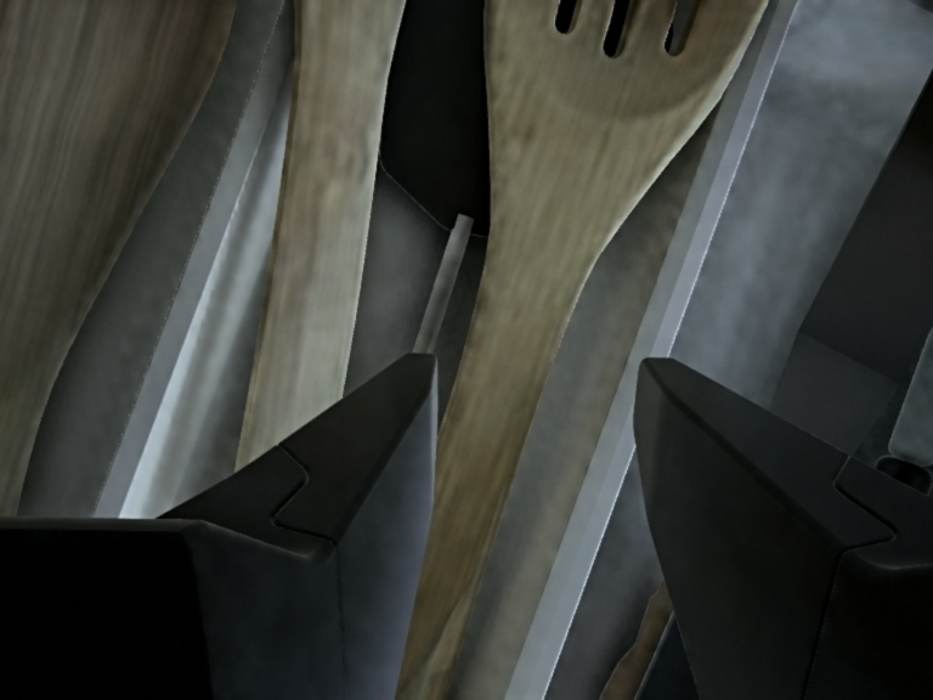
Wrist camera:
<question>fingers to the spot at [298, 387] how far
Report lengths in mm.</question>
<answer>69 mm.</answer>
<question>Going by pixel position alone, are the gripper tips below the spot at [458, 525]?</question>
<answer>No.</answer>
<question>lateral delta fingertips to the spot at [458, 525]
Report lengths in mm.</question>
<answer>Left: 12 mm.</answer>
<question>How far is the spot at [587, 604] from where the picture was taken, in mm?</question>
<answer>220 mm.</answer>
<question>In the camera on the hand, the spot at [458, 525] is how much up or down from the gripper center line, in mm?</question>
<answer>Down: 59 mm.</answer>
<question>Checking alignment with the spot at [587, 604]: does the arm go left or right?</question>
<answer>Right.</answer>
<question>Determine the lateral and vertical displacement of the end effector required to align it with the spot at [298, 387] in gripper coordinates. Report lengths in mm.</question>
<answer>Left: 43 mm, then down: 25 mm.</answer>
